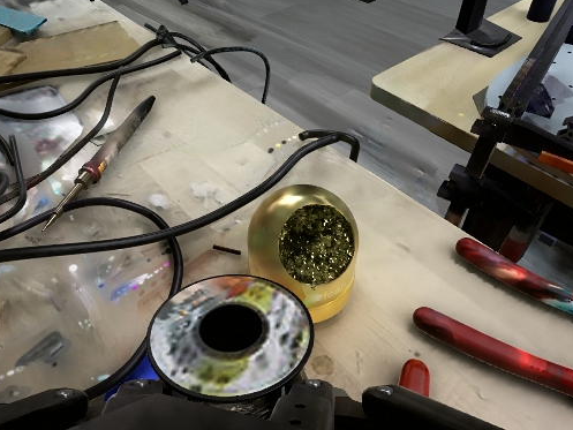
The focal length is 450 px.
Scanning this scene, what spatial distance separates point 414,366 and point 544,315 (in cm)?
9.8

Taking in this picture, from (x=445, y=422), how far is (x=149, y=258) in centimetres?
24.6

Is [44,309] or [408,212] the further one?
[408,212]

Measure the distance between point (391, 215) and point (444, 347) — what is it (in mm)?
105

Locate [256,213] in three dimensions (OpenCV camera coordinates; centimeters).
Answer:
(-1.7, -0.1, 25.7)

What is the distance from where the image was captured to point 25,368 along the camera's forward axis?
0.254 m

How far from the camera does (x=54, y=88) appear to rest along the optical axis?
46.0 cm

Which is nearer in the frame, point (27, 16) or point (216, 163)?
point (216, 163)

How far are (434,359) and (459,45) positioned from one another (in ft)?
1.689

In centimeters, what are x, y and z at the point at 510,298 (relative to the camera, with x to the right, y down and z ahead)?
(13.9, 5.1, 29.0)

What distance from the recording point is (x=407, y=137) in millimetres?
1831

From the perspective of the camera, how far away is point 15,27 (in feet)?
1.771

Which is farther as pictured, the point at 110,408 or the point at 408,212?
the point at 408,212

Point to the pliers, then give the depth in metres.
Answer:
(541, 370), 0.244 metres

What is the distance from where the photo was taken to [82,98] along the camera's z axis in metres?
0.433

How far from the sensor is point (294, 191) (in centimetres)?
25.1

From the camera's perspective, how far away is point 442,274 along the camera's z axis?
0.302 meters

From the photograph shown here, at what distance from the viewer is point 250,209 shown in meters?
0.342
